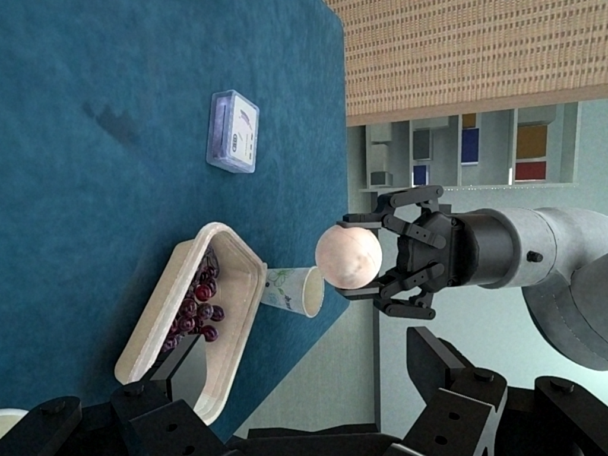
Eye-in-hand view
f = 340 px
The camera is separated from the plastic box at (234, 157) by 39.5 centimetres.
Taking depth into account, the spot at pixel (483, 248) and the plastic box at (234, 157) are 28.3 centimetres apart.
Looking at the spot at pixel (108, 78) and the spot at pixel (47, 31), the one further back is the spot at pixel (108, 78).
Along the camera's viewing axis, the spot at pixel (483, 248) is 31.7 centimetres out.
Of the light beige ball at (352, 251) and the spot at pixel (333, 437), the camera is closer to the spot at pixel (333, 437).
